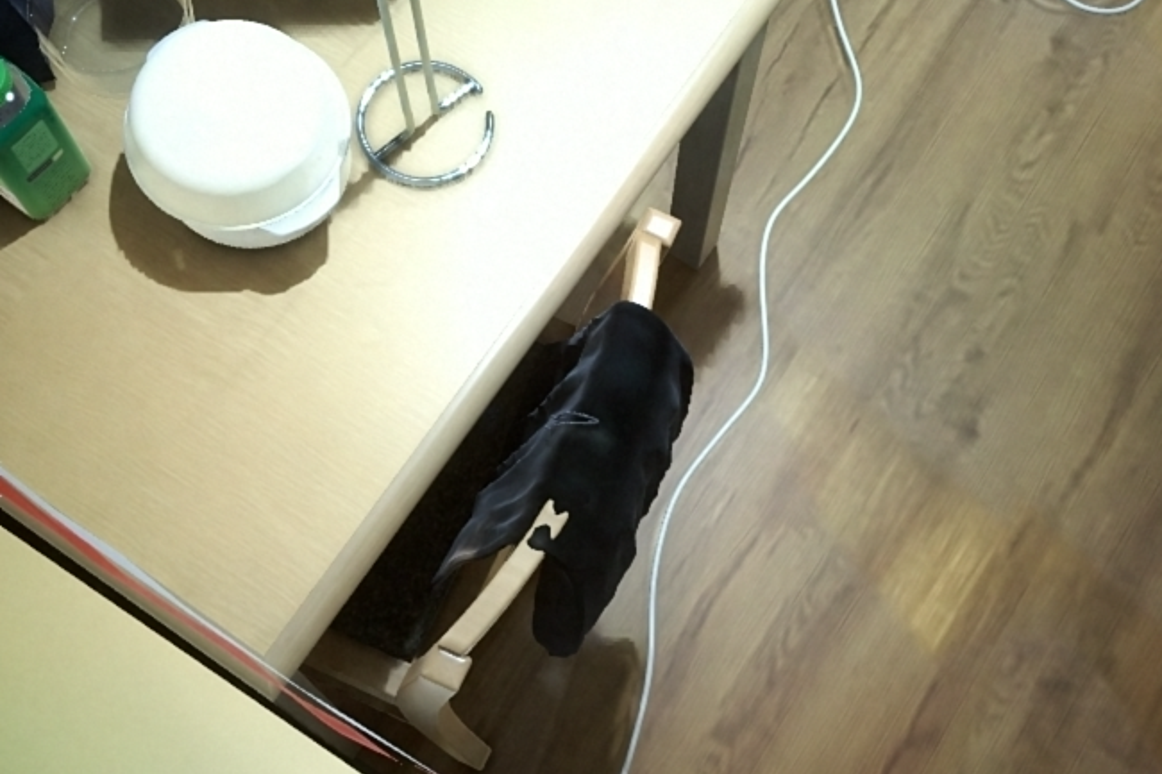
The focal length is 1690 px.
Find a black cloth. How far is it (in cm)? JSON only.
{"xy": [590, 471], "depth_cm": 143.4}
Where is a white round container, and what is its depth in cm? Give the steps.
Pixel: (195, 136)
Edges: (123, 125), (348, 125)
Size in the image = 348 - 123 = 225 px
Real size: about 19.5 cm
Depth = focal length * real size / size in the image = 1690 * 19.5 / 225 = 146.5 cm
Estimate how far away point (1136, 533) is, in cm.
237.4
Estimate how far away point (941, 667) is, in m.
2.292
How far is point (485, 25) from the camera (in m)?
1.694
